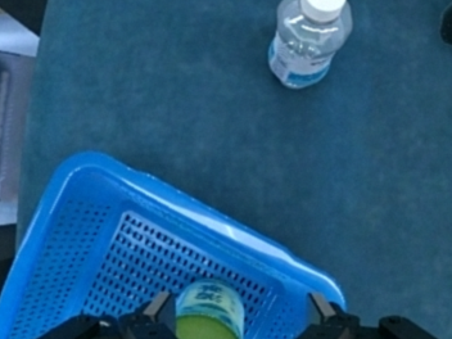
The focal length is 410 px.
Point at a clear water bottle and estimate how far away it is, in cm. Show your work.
Pixel: (307, 48)
Opposite edges: (277, 29), (336, 51)
Apparent size = √((336 - 277)² + (51 - 29)²) = 63 px
Physical size ≈ 4.8 cm
Depth = focal length · physical size / apparent size = 410 · 4.8 / 63 = 31.2 cm
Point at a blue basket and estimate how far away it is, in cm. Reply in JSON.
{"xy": [114, 188], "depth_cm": 36.7}
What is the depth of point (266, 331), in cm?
39.8
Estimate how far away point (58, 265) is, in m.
0.35
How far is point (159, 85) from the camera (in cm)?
42.2
